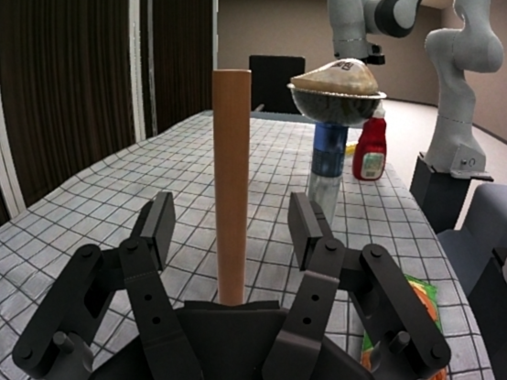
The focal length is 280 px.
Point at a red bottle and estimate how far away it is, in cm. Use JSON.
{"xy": [375, 155], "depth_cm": 53.4}
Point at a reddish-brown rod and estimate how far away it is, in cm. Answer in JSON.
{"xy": [227, 245], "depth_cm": 21.9}
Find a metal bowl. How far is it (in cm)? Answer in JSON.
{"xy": [344, 111], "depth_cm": 29.8}
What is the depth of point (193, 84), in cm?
151.4
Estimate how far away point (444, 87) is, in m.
0.578
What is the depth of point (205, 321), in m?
0.075
